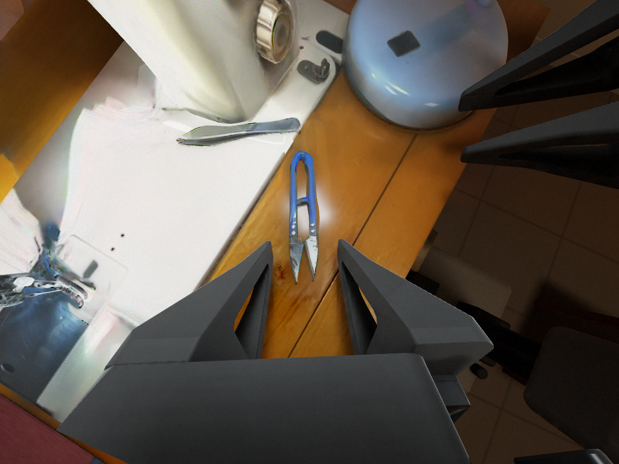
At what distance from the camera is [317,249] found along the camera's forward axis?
0.155 metres

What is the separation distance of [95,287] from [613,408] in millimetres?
652

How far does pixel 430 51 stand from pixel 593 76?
9.4 cm

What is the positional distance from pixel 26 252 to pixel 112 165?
0.096m

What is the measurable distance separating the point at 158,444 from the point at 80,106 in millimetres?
261

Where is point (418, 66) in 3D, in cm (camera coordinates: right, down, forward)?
(8.5, -13.0, 14.4)

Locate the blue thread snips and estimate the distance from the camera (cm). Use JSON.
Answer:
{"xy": [312, 203], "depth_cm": 15.4}

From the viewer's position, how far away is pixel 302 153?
0.516 feet

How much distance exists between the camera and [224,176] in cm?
15.7

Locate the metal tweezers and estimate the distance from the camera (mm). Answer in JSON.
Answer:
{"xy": [199, 136], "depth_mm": 153}

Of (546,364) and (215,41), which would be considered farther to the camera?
(546,364)

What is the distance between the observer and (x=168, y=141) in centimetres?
15.9

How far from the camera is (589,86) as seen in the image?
97mm

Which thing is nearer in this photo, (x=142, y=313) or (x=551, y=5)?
(x=142, y=313)

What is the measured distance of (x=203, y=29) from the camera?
9.7cm

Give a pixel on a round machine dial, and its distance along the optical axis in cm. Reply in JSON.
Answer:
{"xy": [275, 38], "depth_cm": 12.0}

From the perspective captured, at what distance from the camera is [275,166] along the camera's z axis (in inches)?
6.31

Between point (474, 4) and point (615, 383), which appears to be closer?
point (474, 4)

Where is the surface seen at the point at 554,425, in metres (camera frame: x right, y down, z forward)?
(0.410, 0.324, 0.307)

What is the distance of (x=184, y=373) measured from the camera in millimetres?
37
